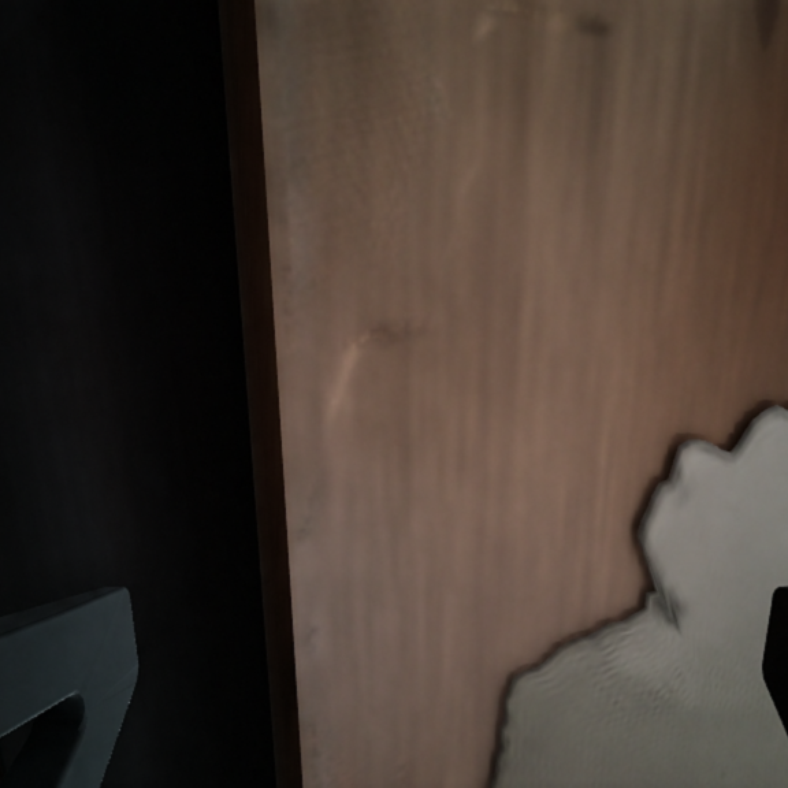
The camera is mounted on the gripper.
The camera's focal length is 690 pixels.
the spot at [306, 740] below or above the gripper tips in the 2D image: below
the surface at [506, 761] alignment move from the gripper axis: right by 0.01 m; down by 0.04 m
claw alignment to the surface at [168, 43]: left by 0.04 m; up by 0.08 m
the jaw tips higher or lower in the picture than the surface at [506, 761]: higher
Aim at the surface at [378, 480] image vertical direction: up
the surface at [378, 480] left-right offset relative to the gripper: left by 0.01 m
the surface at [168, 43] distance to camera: 0.10 m
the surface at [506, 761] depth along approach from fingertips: 0.02 m
